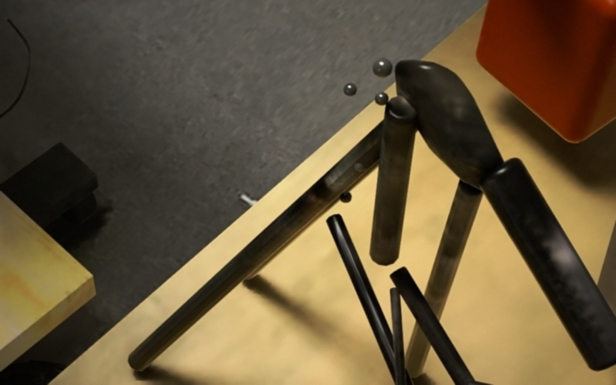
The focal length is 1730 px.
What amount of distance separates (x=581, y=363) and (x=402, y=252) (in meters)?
0.10

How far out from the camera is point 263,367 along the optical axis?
2.606 feet

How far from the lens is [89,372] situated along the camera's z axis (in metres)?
0.79

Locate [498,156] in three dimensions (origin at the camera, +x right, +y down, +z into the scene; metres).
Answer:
(0.065, -0.012, 0.590)

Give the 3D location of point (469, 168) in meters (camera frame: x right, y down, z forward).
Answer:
(0.055, -0.008, 0.592)

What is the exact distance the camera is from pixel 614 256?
0.73 metres

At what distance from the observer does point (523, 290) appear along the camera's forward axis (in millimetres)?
820

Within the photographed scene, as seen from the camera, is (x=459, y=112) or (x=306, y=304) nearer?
(x=459, y=112)

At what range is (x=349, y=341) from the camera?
31.60 inches

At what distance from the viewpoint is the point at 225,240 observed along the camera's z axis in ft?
2.73

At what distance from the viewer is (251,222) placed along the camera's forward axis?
0.84 meters

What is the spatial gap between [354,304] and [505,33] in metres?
0.15

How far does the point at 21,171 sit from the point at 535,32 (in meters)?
1.12

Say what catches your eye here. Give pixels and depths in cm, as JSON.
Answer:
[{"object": "black tripod", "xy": [585, 316], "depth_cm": 58.7}]

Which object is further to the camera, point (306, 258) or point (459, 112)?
point (306, 258)

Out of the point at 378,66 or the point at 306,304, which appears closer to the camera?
the point at 378,66

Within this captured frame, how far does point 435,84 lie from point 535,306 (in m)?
0.26

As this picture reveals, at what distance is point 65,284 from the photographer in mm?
1721
